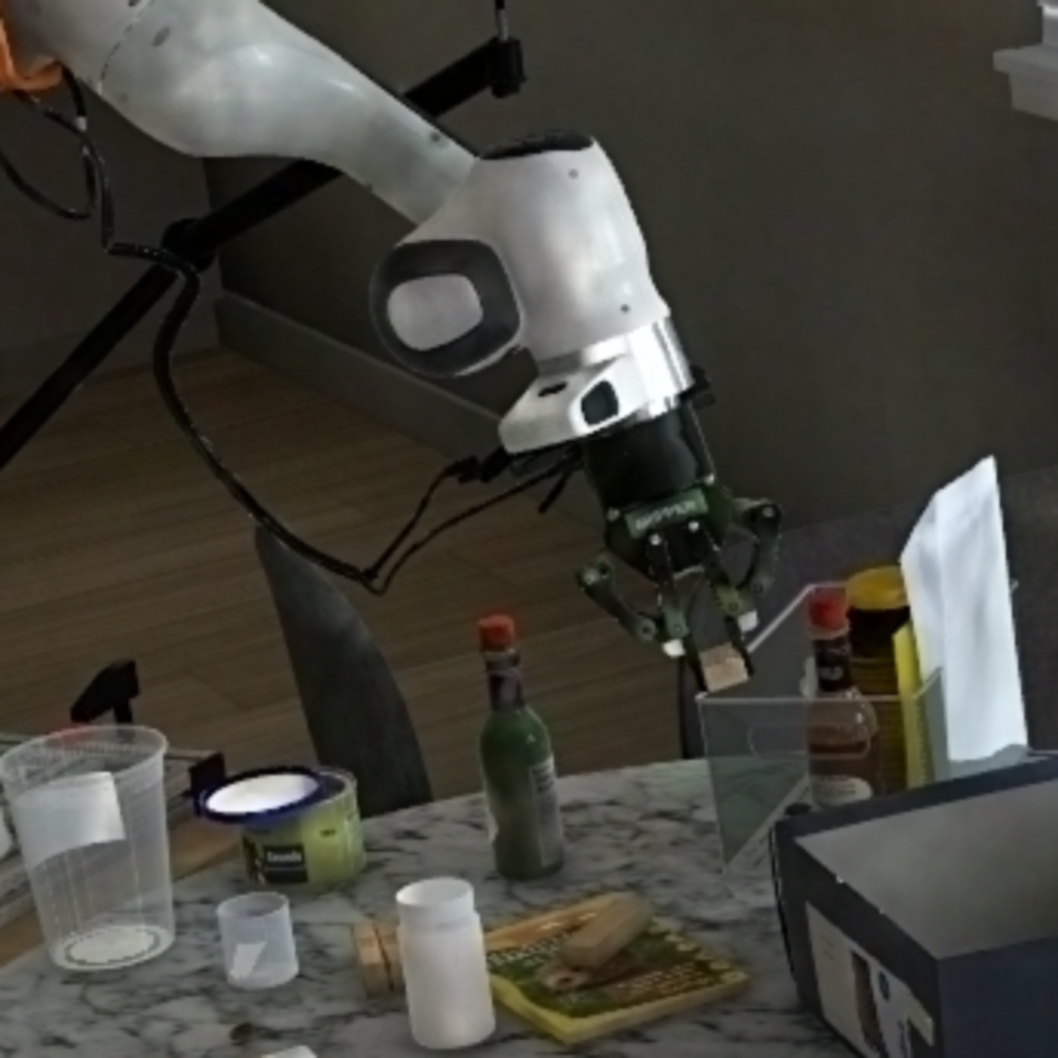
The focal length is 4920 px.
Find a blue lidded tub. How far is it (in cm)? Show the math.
Pixel: (306, 847)
Endpoints: (240, 836), (359, 821)
Size in pixels = sqrt((359 - 240)**2 + (836 - 821)**2) = 120 px
Physical size ~ 8.2 cm
Distance from the camera = focal length * physical size / size in pixels = 4920 * 8.2 / 120 = 336.2 cm
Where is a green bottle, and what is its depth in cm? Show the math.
Pixel: (515, 804)
Endpoints: (500, 649), (533, 879)
Size in pixels = sqrt((533 - 500)**2 + (879 - 649)**2) = 232 px
Physical size ~ 15.9 cm
Distance from the camera = focal length * physical size / size in pixels = 4920 * 15.9 / 232 = 337.2 cm
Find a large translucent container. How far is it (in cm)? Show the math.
Pixel: (118, 831)
Endpoints: (78, 729), (90, 968)
Size in pixels = sqrt((90 - 78)**2 + (968 - 729)**2) = 239 px
Physical size ~ 16.6 cm
Distance from the camera = focal length * physical size / size in pixels = 4920 * 16.6 / 239 = 341.7 cm
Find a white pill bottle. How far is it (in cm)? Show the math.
Pixel: (441, 970)
Endpoints: (438, 922), (456, 1048)
Size in pixels = sqrt((456 - 438)**2 + (1048 - 922)**2) = 127 px
Physical size ~ 8.1 cm
Distance from the camera = focal length * physical size / size in pixels = 4920 * 8.1 / 127 = 313.8 cm
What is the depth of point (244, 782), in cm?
337.9
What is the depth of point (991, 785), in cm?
302.3
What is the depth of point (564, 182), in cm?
297.4
